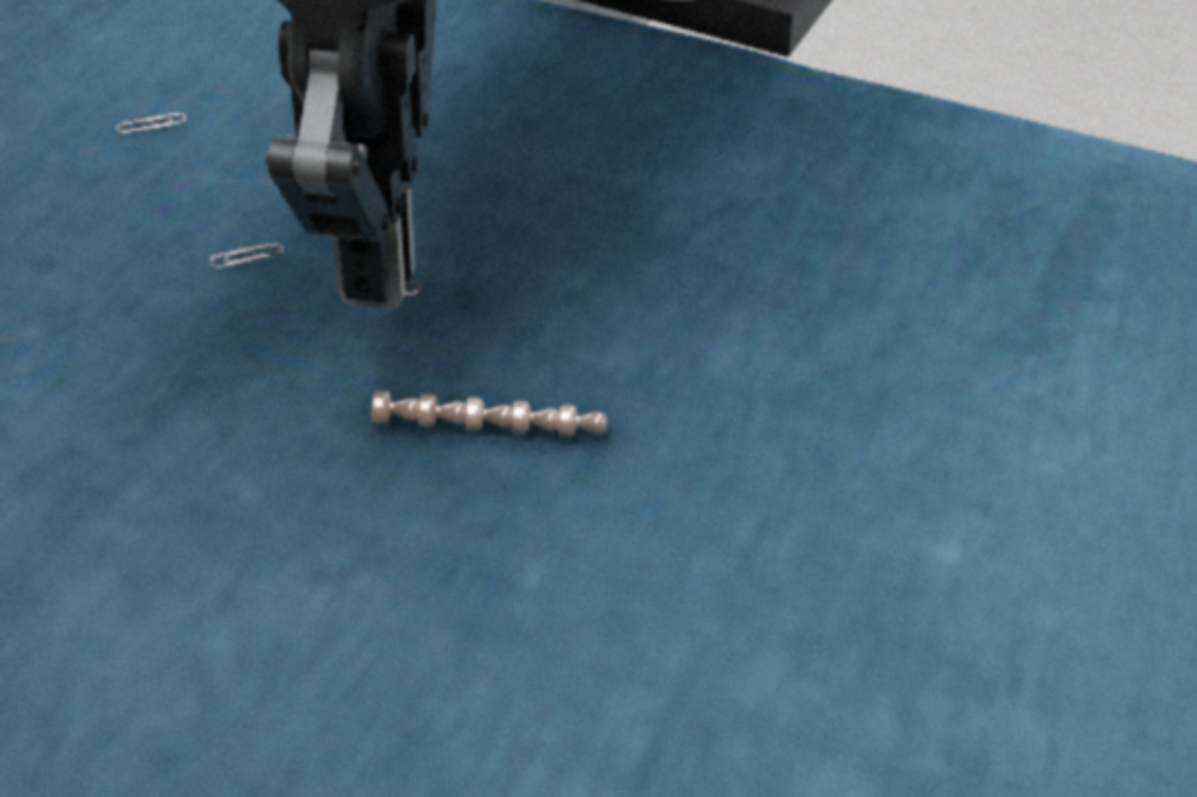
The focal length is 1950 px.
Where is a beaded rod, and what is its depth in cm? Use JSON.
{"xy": [507, 419], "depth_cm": 66.6}
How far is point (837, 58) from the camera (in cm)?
229.4
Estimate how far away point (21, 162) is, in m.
0.769
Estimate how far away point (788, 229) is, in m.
0.770
